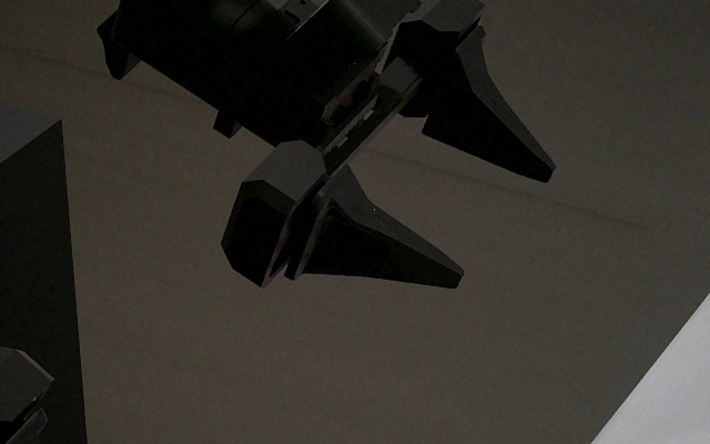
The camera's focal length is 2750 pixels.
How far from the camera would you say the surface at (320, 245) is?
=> 4.1 ft
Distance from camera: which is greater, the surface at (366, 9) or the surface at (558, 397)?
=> the surface at (558, 397)
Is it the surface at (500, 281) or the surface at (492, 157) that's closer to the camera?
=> the surface at (492, 157)
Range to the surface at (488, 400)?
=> 8.7 ft
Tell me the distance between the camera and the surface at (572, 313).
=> 9.1 ft
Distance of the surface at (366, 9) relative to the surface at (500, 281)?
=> 5.3 ft
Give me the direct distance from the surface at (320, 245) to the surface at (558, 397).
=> 4.7 ft
